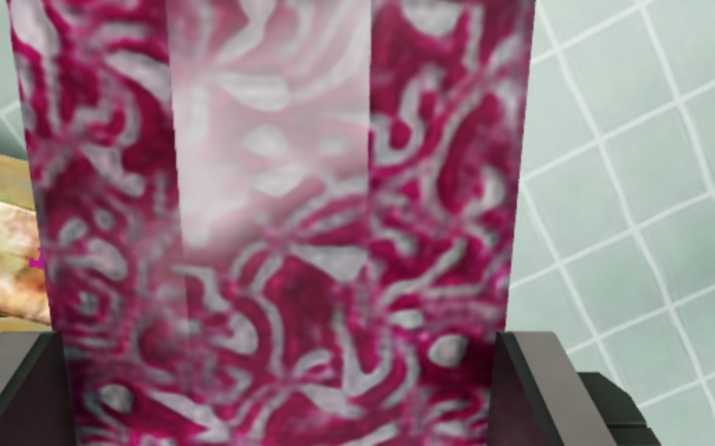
lens-to-spot at pixel (433, 21) distance: 86 mm
depth of the spot at pixel (288, 287): 95 mm
measured distance the spot at pixel (532, 17) to the spot at pixel (433, 21): 11 mm
the spot at pixel (412, 135) camera range: 90 mm
camera depth of the spot at pixel (306, 46): 85 mm
measured distance the spot at pixel (412, 135) to the spot at pixel (402, 213): 9 mm
sensor-to-spot at pixel (230, 153) distance: 89 mm
